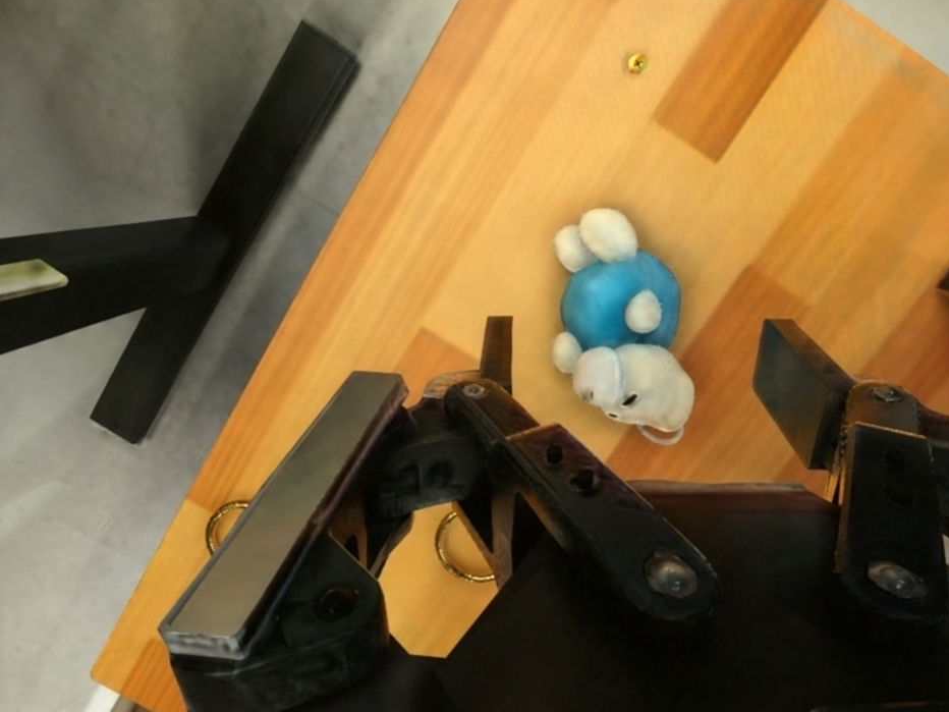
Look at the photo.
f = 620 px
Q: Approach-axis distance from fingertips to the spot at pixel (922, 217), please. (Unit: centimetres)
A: 6.5 centimetres
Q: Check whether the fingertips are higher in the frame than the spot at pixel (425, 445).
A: Yes
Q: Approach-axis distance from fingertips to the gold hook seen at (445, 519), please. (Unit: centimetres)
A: 4.3 centimetres
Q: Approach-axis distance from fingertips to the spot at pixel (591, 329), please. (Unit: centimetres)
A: 3.6 centimetres
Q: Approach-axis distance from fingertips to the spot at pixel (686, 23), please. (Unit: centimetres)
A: 8.0 centimetres
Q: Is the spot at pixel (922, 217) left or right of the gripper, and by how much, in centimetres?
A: Right by 11.4 centimetres
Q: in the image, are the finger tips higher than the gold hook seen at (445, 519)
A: Yes
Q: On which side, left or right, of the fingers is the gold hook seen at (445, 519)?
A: Left
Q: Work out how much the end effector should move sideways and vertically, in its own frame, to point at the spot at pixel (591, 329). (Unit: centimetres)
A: Left by 0.7 centimetres; down by 1.3 centimetres
